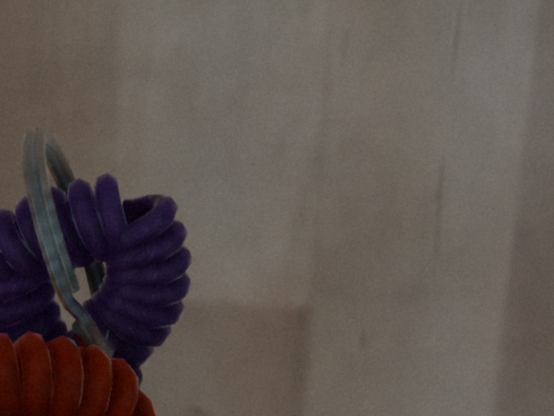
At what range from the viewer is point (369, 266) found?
8.37 inches

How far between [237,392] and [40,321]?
4.89 inches

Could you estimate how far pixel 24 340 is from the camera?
8.2 centimetres

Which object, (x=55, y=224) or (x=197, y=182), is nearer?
(x=55, y=224)

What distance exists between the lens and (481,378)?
22.0 cm

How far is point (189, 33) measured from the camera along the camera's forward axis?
0.200 meters

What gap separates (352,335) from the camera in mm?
215

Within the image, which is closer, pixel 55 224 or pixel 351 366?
pixel 55 224

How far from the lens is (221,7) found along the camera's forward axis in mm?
199

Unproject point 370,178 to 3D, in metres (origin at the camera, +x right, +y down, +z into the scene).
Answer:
(0.022, -0.007, 0.209)

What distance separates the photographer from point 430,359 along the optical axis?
21.8 cm

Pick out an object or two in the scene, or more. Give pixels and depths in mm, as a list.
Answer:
- purple spiral plastic bracelet (133,311): 96 mm

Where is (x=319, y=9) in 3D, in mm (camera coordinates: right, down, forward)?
(9, -44, 201)

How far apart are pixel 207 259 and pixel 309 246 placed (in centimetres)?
2.4

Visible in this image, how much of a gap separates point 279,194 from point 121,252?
0.114 m

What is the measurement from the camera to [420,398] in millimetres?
220

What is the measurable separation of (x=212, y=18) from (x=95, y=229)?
0.115 m
